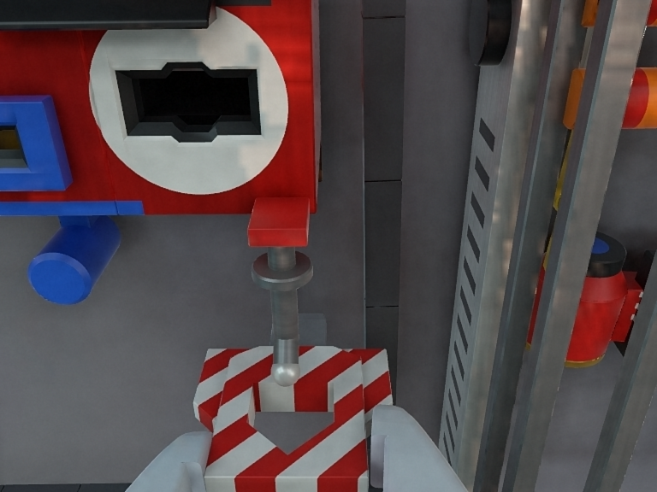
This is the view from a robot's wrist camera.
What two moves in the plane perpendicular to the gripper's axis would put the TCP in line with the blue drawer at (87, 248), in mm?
45 left, 17 up
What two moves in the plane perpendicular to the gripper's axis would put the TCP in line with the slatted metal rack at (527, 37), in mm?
33 right, 57 up
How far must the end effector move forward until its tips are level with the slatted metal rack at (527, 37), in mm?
30
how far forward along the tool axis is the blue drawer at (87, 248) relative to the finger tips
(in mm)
32
